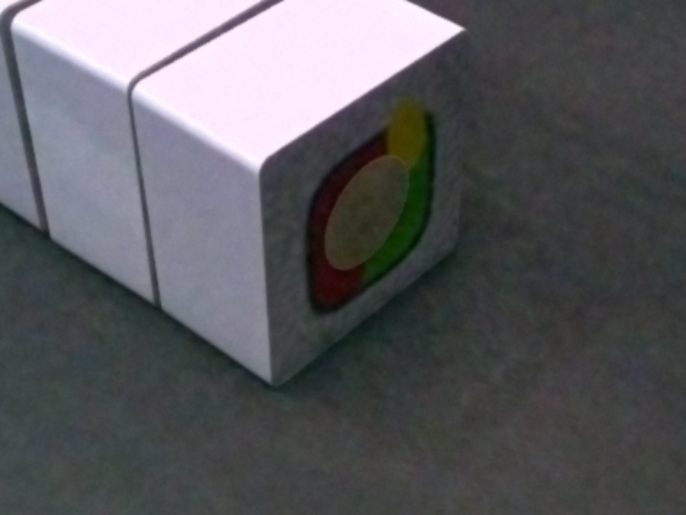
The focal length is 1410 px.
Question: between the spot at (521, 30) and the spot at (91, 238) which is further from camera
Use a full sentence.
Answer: Between the spot at (521, 30) and the spot at (91, 238), the more distant from the lens is the spot at (521, 30).

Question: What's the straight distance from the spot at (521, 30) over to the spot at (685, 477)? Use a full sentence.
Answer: In the real scene, the spot at (521, 30) and the spot at (685, 477) are separated by 9.9 cm, point to point.

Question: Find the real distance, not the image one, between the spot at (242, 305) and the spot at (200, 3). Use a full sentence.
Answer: Going straight from the spot at (242, 305) to the spot at (200, 3) covers 3.9 cm.

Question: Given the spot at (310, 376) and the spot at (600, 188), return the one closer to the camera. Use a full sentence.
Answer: Of the spot at (600, 188) and the spot at (310, 376), the one nearer the lens is the spot at (310, 376).

